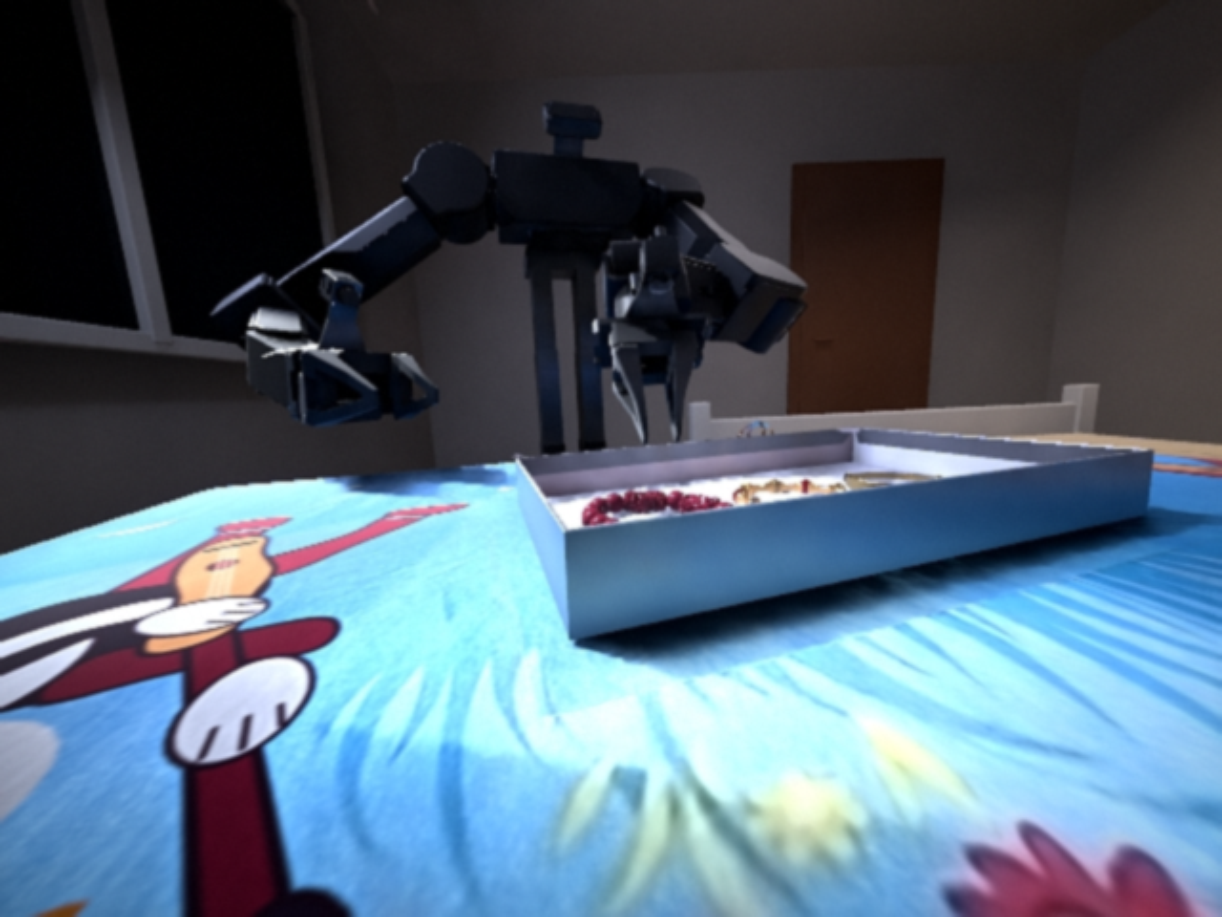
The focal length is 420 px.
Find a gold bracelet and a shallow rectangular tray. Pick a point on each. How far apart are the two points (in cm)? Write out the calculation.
Gold bracelet: at (776, 488), depth ≈ 27.8 cm
Shallow rectangular tray: at (1007, 499), depth ≈ 18.0 cm
Difference across the image ≈ 6.1 cm
Depth difference = 27.8 − 18.0 = 9.8 cm
Straight-line distance = √(difference across the image² + depth difference²) = √(6.1² + 9.8²) = 11.5 cm
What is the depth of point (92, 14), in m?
0.943
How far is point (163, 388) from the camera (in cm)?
109.4
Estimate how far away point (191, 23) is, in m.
1.211
